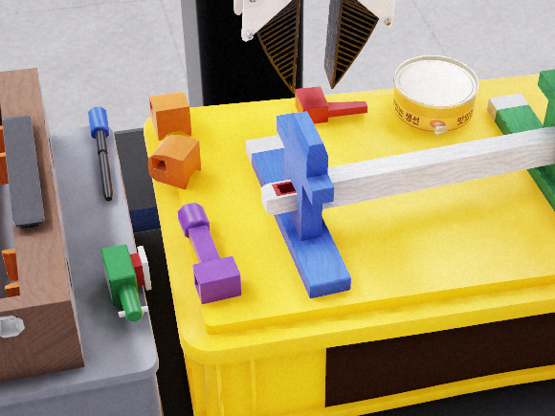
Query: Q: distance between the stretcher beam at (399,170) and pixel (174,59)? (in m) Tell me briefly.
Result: Roughly 1.77 m in a straight line.
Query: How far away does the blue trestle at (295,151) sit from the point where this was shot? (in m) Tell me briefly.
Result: Somewhere near 0.79 m.
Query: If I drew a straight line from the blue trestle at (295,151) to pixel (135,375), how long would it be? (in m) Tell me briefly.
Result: ~0.19 m
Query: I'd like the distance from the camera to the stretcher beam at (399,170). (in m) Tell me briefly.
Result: The stretcher beam at (399,170) sits about 0.83 m away.
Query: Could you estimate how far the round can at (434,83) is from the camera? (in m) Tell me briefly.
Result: The depth is 0.95 m.
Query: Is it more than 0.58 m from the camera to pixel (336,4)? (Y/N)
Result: Y
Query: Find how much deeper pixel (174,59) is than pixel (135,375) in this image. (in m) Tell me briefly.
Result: Looks like 1.79 m.
